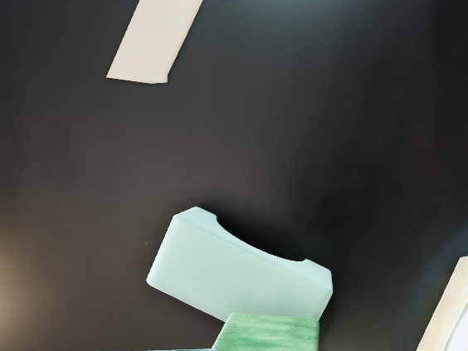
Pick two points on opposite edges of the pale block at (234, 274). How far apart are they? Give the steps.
Real size ≈ 6.1 cm
Edges: (162, 240), (320, 316)
Size in the image = √((320 - 162)² + (316 - 240)²) = 175 px
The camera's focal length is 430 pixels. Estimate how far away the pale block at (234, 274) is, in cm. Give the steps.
Depth = focal length × real size / size in the image = 430 × 6.1 / 175 = 15.0 cm
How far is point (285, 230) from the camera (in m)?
0.176
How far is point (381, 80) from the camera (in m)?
0.165
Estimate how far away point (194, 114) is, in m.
0.173
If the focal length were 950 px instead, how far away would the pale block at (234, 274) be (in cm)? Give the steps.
Depth = focal length × real size / size in the image = 950 × 6.1 / 175 = 33.1 cm
